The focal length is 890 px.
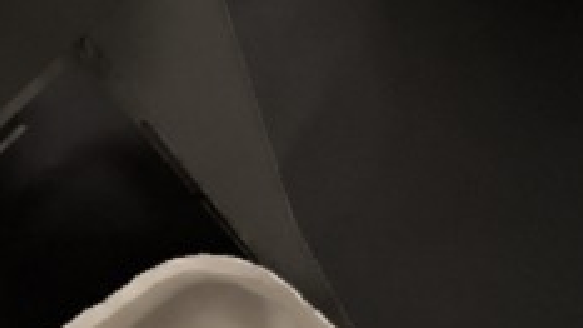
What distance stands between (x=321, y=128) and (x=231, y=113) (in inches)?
3.41

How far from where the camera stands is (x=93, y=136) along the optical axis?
0.214 metres

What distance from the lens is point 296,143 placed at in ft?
0.713

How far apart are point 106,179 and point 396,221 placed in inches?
2.80

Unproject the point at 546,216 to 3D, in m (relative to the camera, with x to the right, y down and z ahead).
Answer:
(0.061, 0.013, 0.220)

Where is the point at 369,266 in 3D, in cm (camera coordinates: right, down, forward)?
(1.8, 2.5, 21.6)

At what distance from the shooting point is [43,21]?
12.2cm

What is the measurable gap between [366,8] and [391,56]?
0.013m

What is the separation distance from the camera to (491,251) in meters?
0.218

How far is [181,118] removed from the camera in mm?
130

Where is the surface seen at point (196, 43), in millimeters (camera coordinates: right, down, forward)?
(-14, -17, 128)

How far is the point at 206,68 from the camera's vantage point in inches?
5.09

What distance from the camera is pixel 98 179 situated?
0.698 feet

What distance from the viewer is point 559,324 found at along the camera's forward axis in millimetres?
217

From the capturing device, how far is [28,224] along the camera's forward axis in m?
0.210
